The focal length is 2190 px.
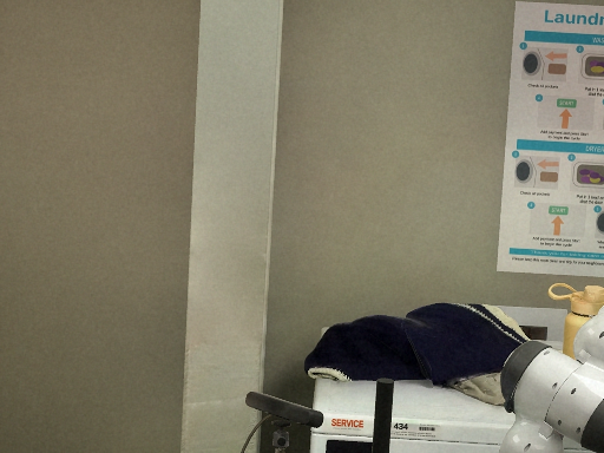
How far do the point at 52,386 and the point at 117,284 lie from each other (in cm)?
28.4

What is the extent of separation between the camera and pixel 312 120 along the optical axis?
4.85m

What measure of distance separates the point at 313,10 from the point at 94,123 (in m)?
0.55

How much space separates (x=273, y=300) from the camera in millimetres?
4941

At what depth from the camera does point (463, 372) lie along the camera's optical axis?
172.96 inches

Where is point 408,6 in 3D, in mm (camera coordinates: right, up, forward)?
(234, 482, 4793)

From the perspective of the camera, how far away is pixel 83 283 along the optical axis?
194.71 inches

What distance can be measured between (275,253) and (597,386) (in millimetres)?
1662

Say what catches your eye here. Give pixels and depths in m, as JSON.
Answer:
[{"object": "dark blue knitted cloth", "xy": [363, 348], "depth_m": 4.437}]

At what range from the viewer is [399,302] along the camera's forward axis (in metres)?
4.93

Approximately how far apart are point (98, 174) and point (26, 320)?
0.38 m

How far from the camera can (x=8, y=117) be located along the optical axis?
487.0 centimetres

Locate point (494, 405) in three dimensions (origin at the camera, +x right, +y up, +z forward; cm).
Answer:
(37.9, -35.2, 430.0)

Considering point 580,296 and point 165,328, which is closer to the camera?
point 580,296

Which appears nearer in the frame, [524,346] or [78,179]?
[524,346]

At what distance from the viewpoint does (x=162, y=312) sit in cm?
495.4

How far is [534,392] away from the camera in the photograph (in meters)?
3.37
